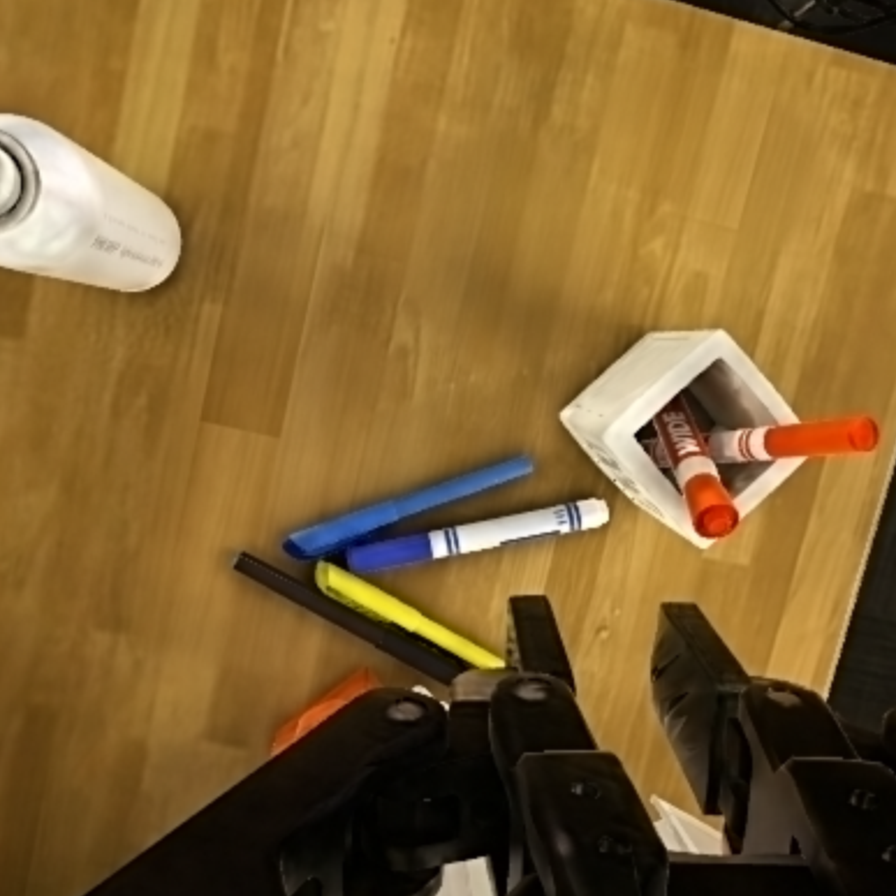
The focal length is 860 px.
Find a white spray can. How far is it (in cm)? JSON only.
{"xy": [19, 163], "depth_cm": 26.2}
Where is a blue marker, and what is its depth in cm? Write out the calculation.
Pixel: (522, 464)
Opposite edges: (396, 509), (532, 462)
Size in the image = √((532 − 396)² + (509 − 462)²) = 144 px
Real size ≈ 7.4 cm
Distance = focal length × real size ÷ size in the image = 860 × 7.4 ÷ 144 = 44.2 cm
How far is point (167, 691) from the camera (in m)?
0.451
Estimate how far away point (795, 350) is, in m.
0.456
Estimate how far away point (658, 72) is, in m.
0.430
